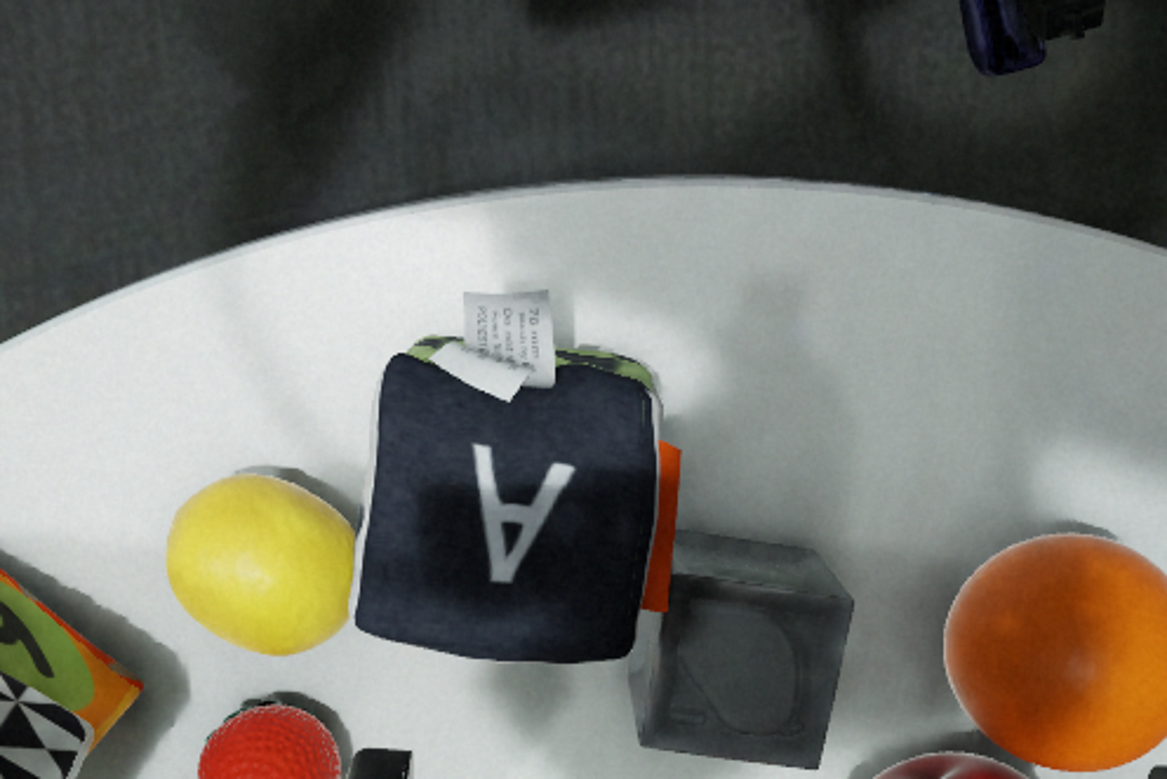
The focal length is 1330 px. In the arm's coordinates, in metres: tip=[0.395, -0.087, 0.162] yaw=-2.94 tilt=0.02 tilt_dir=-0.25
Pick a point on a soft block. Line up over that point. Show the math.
Soft block: pixel (518, 516)
Going straight down, the gripper lands at: (640, 467)
Gap right in the image: about -0.031 m
Gap up in the image: about -0.014 m
Image right, in the arm's axes = (cos(yaw), sin(yaw)) = (cos(-2.94), sin(-2.94)) = (-0.980, -0.200)
Image up, in the arm's axes = (-sin(yaw), cos(yaw)) = (0.200, -0.980)
Move = gap right * image right + gap up * image up = -0.031 * (-0.980, -0.200) + (-0.014) * (0.200, -0.980) = (0.028, 0.020) m
Target = tip + move = (0.395, -0.087) + (0.028, 0.020) = (0.423, -0.067) m
Length of the move = sqrt(0.028^2 + 0.020^2) = 0.034 m
Lined up before moving (within 0.02 m)? 0.034 >= 0.02, so no
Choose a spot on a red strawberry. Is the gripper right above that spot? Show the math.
Red strawberry: pixel (250, 758)
Going straight down, the gripper lands at: (640, 467)
Gap right in the image: about -0.111 m
Gap up in the image: about -0.103 m
Image right, in the arm's axes = (cos(yaw), sin(yaw)) = (cos(-2.94), sin(-2.94)) = (-0.980, -0.200)
Image up, in the arm's axes = (-sin(yaw), cos(yaw)) = (0.200, -0.980)
Move = gap right * image right + gap up * image up = -0.111 * (-0.980, -0.200) + (-0.103) * (0.200, -0.980) = (0.088, 0.123) m
Target = tip + move = (0.395, -0.087) + (0.088, 0.123) = (0.483, 0.036) m
Length of the move = sqrt(0.088^2 + 0.123^2) = 0.151 m
Lined up (within 0.02 m)? 0.151 >= 0.02, so no
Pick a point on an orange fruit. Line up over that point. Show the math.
Orange fruit: pixel (1038, 646)
Going straight down, the gripper lands at: (640, 467)
Gap right in the image: about 0.117 m
Gap up in the image: about -0.051 m
Image right, in the arm's axes = (cos(yaw), sin(yaw)) = (cos(-2.94), sin(-2.94)) = (-0.980, -0.200)
Image up, in the arm's axes = (-sin(yaw), cos(yaw)) = (0.200, -0.980)
Move = gap right * image right + gap up * image up = 0.117 * (-0.980, -0.200) + (-0.051) * (0.200, -0.980) = (-0.125, 0.027) m
Target = tip + move = (0.395, -0.087) + (-0.125, 0.027) = (0.270, -0.060) m
Length of the move = sqrt((-0.125)^2 + 0.027^2) = 0.128 m
Lined up before moving (within 0.02 m)? 0.128 >= 0.02, so no
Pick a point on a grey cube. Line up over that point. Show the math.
Grey cube: pixel (739, 667)
Going straight down, the gripper lands at: (640, 467)
Gap right in the image: about 0.034 m
Gap up in the image: about -0.063 m
Image right, in the arm's axes = (cos(yaw), sin(yaw)) = (cos(-2.94), sin(-2.94)) = (-0.980, -0.200)
Image up, in the arm's axes = (-sin(yaw), cos(yaw)) = (0.200, -0.980)
Move = gap right * image right + gap up * image up = 0.034 * (-0.980, -0.200) + (-0.063) * (0.200, -0.980) = (-0.046, 0.055) m
Target = tip + move = (0.395, -0.087) + (-0.046, 0.055) = (0.349, -0.032) m
Length of the move = sqrt((-0.046)^2 + 0.055^2) = 0.072 m
Lined up before moving (within 0.02 m)? 0.072 >= 0.02, so no
